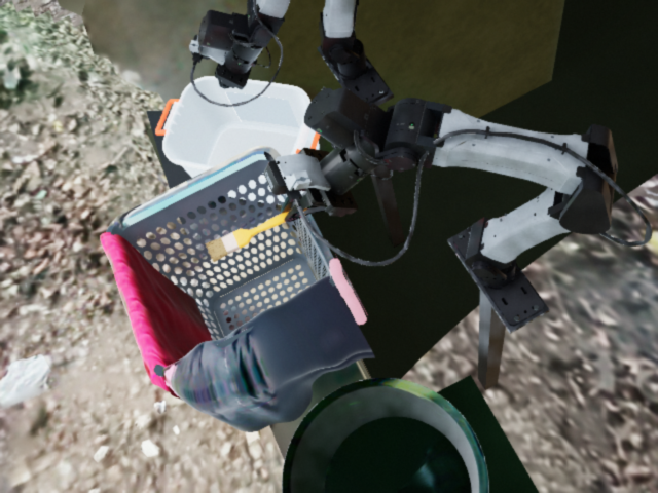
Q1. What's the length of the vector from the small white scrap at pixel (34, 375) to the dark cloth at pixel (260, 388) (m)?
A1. 1.64

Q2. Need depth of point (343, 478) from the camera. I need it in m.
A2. 1.33

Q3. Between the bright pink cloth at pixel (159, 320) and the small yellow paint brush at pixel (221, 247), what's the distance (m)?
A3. 0.25

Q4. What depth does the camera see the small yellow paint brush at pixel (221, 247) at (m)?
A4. 1.01

